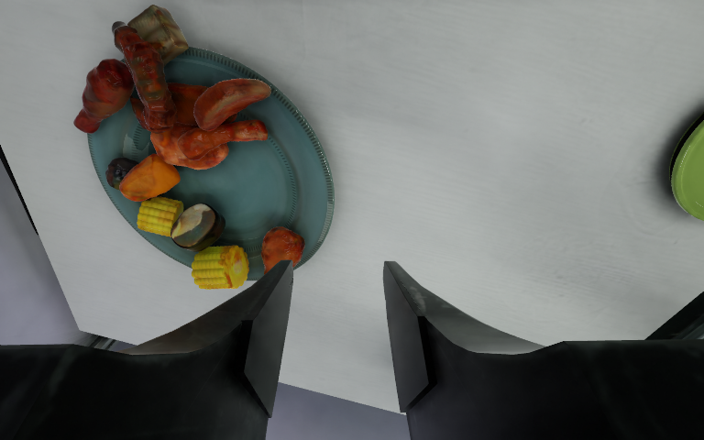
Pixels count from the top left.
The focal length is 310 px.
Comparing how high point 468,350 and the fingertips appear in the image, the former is lower.
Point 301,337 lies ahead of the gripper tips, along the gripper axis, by 8cm.
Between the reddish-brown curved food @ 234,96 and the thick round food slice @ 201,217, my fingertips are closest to the reddish-brown curved food.
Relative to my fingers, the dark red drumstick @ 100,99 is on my left.
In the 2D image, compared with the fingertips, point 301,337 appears lower.
